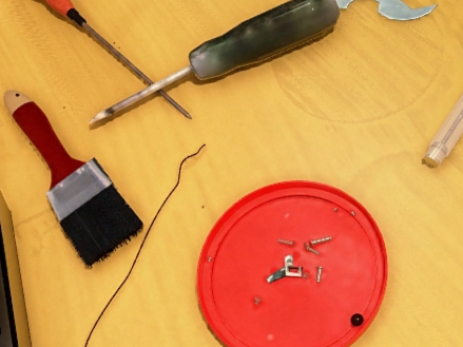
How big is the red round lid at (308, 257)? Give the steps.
Real size ≈ 12.1 cm
Edge pixels: (224, 342), (361, 205)
Size in the image = √((361 - 224)² + (342 - 205)²) = 194 px
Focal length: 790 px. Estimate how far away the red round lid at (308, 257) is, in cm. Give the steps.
Distance from the camera = focal length · real size / size in the image = 790 · 12.1 / 194 = 49.3 cm
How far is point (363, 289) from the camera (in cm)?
47.4
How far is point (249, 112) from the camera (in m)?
0.571
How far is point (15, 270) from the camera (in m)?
0.528
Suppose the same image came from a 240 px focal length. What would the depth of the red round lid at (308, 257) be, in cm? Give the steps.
Distance from the camera = focal length · real size / size in the image = 240 · 12.1 / 194 = 15.0 cm
